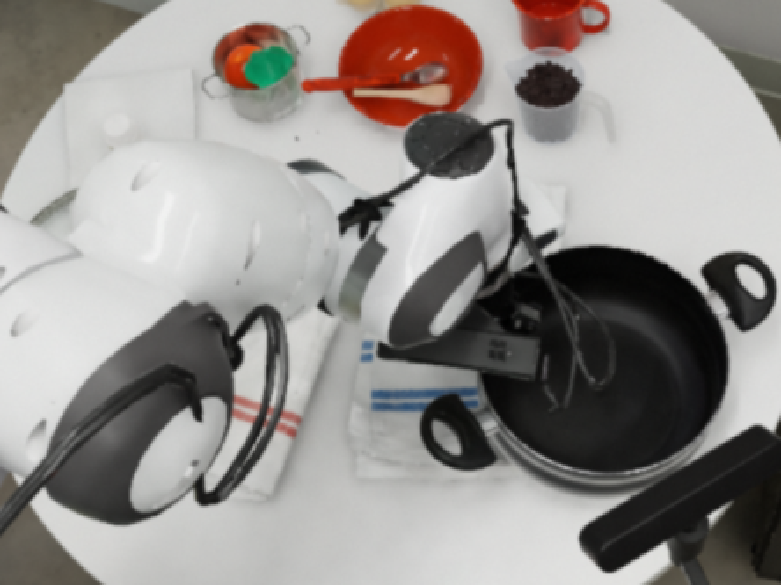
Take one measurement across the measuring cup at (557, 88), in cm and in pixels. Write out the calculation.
Real size ≈ 10.2 cm
Edge pixels: (545, 47), (572, 136)
Apparent size = √((572 − 545)² + (136 − 47)²) = 93 px
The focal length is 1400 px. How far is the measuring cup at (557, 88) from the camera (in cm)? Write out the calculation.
Depth = focal length × real size ÷ apparent size = 1400 × 10.2 ÷ 93 = 153.5 cm
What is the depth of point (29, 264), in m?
0.684
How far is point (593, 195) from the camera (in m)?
1.553
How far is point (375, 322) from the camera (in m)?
1.049
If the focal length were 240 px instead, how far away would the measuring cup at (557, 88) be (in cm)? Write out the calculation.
Depth = focal length × real size ÷ apparent size = 240 × 10.2 ÷ 93 = 26.3 cm
